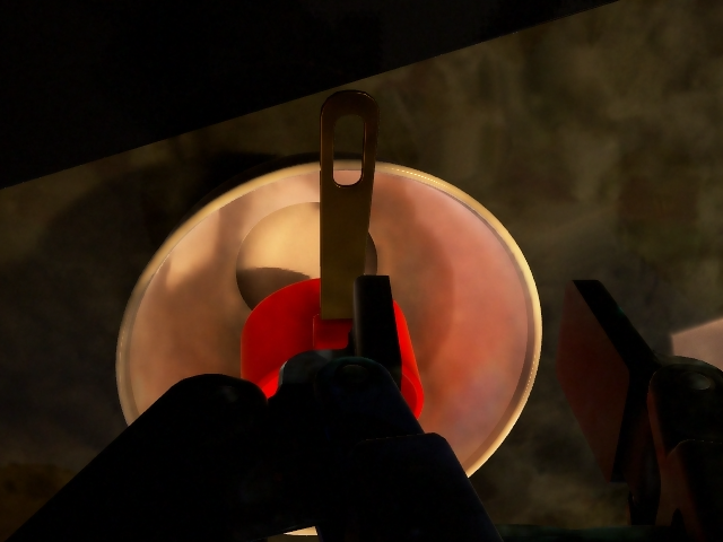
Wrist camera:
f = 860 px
the point at (278,116) camera range:
26.6 centimeters
lens-to-point at (481,70) distance:
27.2 centimeters
distance from camera to the point at (149,369):
23.9 centimeters
closer to camera (the point at (375,513) vs the point at (106,9)):
The point at (375,513)
straight-line distance the point at (481,70) to the point at (375,513):
20.4 centimeters
distance from the point at (278,116) to the point at (529,351):
10.4 centimeters
